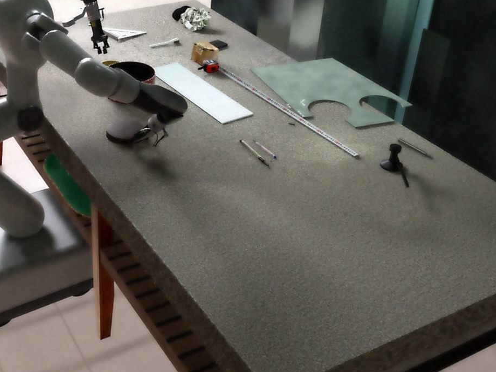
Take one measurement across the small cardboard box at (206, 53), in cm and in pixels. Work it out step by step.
True size ~ 12.3 cm
Edges: (192, 52), (218, 55)
Size in the image = sqrt((218 - 192)**2 + (55 - 52)**2) = 26 px
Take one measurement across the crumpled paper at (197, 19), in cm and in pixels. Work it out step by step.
True size ~ 14.6 cm
Edges: (180, 18), (208, 20)
Size in the image = sqrt((208 - 180)**2 + (20 - 18)**2) = 28 px
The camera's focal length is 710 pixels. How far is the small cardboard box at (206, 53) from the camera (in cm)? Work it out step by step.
Depth = focal length * true size / size in the image = 710 * 12.3 / 26 = 335.9 cm
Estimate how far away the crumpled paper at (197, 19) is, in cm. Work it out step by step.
Depth = focal length * true size / size in the image = 710 * 14.6 / 28 = 370.2 cm
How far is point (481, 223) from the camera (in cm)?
223.2
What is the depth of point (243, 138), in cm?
264.8
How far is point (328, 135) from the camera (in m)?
2.657
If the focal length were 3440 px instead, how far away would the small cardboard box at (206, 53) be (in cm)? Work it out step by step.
Depth = focal length * true size / size in the image = 3440 * 12.3 / 26 = 1627.4 cm
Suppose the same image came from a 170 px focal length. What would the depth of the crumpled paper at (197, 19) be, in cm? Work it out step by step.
Depth = focal length * true size / size in the image = 170 * 14.6 / 28 = 88.6 cm
